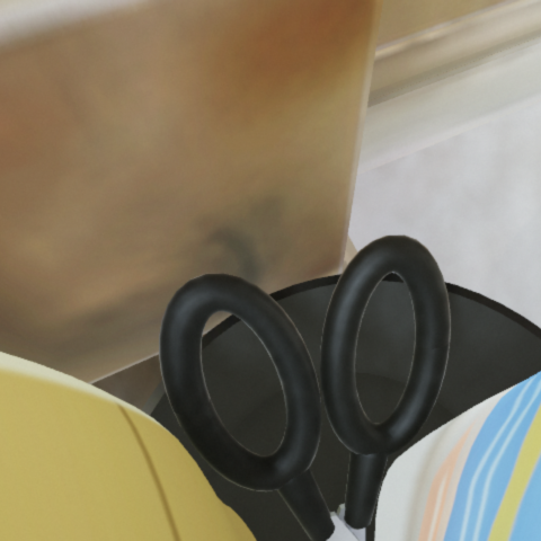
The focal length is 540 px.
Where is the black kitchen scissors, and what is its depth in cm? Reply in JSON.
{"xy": [264, 470], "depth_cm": 13.5}
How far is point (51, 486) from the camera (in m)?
0.076
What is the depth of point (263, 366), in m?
0.180
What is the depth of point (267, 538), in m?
0.200
